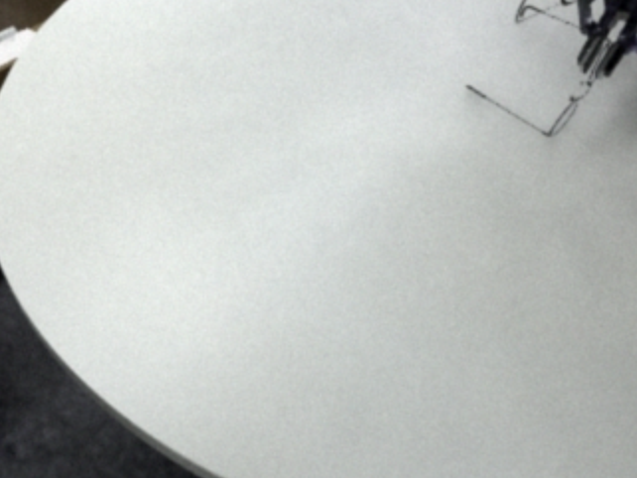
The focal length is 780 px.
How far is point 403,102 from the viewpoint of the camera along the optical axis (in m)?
0.950

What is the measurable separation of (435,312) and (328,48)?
0.448 m

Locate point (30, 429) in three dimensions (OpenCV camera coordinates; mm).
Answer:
(-551, 366, 1459)

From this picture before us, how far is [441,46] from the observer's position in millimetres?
1029

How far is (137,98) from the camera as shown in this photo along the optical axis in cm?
96.5

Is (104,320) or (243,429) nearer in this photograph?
(243,429)

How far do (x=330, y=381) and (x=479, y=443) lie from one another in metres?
0.131

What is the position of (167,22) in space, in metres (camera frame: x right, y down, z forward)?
(-0.213, -0.306, 1.084)

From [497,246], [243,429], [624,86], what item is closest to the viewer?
[243,429]

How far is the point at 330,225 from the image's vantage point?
811 millimetres

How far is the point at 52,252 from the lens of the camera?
30.97 inches

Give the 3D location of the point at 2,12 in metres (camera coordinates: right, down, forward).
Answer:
(-0.891, -0.640, 2.128)

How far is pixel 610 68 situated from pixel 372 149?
10.62 inches

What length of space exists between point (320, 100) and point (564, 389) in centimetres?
45.5

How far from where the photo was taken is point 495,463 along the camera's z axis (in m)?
0.631

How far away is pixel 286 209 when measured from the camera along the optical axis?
2.713 ft

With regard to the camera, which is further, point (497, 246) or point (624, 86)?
point (624, 86)

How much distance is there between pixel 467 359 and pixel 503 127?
0.329m

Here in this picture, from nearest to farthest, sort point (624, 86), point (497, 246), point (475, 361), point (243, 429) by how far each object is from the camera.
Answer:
point (243, 429) → point (475, 361) → point (497, 246) → point (624, 86)

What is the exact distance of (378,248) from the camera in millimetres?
788

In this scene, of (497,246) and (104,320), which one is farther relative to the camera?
(497,246)

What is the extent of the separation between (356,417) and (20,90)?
62.9cm

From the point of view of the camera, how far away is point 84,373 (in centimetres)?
68.7
